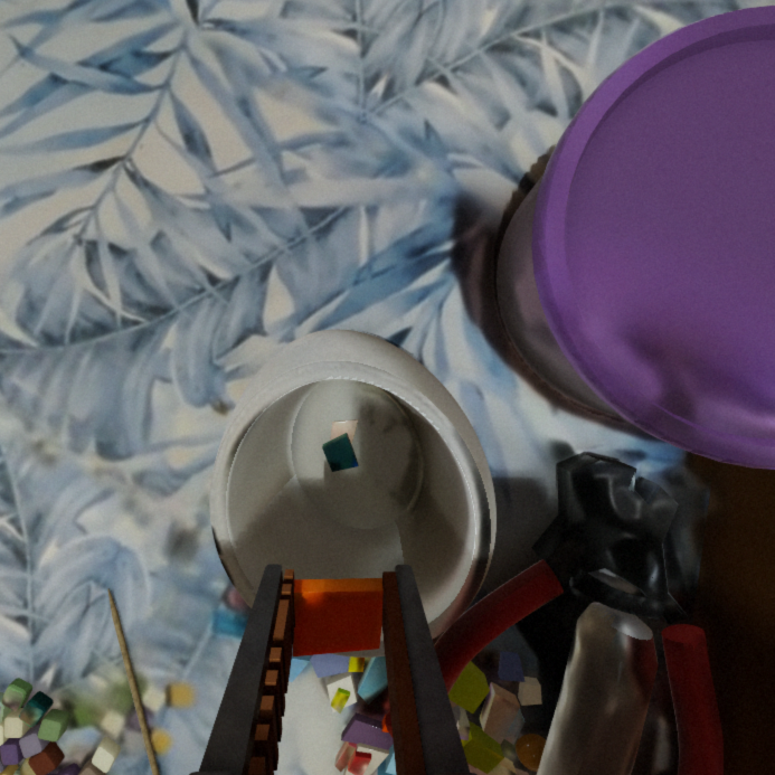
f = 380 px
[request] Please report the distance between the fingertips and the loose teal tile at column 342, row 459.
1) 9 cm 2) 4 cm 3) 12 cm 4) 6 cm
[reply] 1) 9 cm
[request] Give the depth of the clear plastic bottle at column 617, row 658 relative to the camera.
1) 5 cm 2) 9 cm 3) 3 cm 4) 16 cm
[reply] 4) 16 cm
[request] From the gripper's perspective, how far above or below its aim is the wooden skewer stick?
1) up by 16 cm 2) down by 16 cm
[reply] 2) down by 16 cm
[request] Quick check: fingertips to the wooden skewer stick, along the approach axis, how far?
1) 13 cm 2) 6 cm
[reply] 2) 6 cm
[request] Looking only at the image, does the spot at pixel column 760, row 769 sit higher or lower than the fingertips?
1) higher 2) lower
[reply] 2) lower
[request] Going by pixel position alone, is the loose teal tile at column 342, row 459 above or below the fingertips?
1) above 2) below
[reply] 1) above
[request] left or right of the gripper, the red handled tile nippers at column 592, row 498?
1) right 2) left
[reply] 1) right
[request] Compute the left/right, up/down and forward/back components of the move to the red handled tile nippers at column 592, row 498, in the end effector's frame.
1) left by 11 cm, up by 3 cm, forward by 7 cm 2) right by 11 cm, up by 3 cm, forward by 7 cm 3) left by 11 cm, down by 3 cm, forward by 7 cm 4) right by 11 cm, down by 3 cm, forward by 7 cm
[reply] 4) right by 11 cm, down by 3 cm, forward by 7 cm
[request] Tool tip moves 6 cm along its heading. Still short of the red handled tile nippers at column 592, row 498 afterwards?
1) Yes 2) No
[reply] 1) Yes
